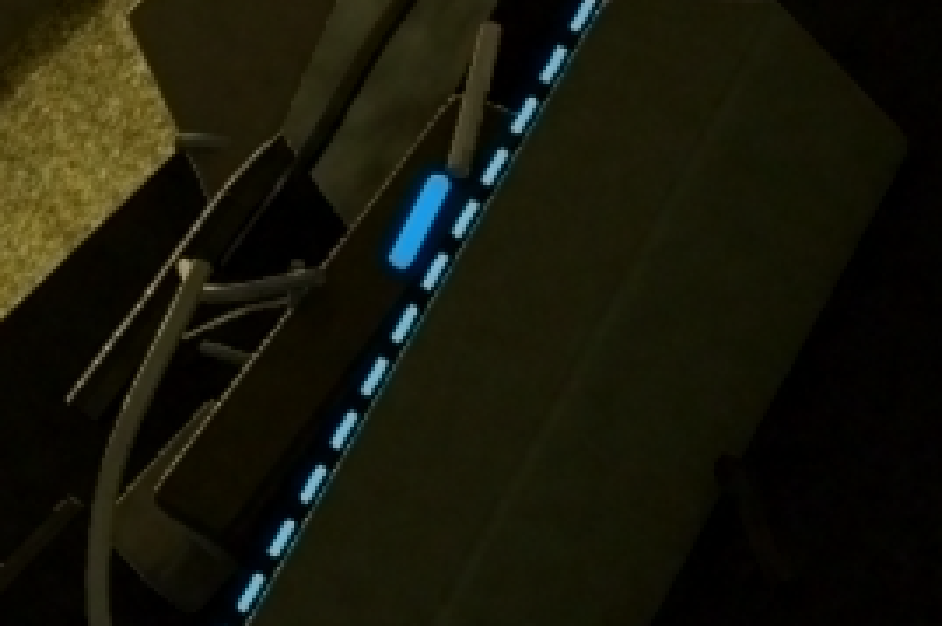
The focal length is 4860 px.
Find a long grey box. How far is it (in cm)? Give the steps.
Location: (548, 319)
Edge pixels: (402, 347), (706, 520)
Size in pixels = √((706 - 402)² + (520 - 347)²) = 350 px
Physical size ≈ 8.8 cm
Depth = focal length · physical size / size in pixels = 4860 · 8.8 / 350 = 122.2 cm
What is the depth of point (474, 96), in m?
1.281
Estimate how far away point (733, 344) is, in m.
1.209
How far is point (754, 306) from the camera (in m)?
1.212
